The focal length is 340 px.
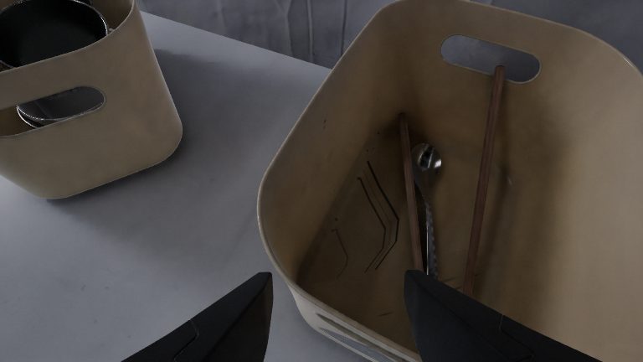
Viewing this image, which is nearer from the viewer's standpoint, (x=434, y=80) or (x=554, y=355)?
(x=554, y=355)

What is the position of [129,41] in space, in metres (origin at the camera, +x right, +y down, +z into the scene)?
(-0.139, -0.101, 0.244)

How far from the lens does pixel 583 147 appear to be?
242 millimetres

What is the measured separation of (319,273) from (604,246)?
0.626 feet

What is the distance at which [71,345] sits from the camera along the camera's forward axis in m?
0.26

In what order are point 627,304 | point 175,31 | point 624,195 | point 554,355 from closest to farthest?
point 554,355, point 627,304, point 624,195, point 175,31

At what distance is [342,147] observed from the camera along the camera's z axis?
0.916ft

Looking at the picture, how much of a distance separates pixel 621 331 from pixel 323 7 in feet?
1.47

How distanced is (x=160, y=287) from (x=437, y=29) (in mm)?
313

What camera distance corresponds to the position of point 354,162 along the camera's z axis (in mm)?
338

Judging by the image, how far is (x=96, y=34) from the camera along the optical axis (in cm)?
31.1

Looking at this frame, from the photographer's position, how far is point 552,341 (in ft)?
0.20

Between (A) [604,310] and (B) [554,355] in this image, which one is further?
(A) [604,310]

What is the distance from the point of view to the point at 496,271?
0.934 ft

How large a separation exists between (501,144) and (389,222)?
0.14 m

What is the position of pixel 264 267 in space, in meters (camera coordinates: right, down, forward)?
(-0.049, 0.075, 0.292)

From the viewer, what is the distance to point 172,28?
0.47m
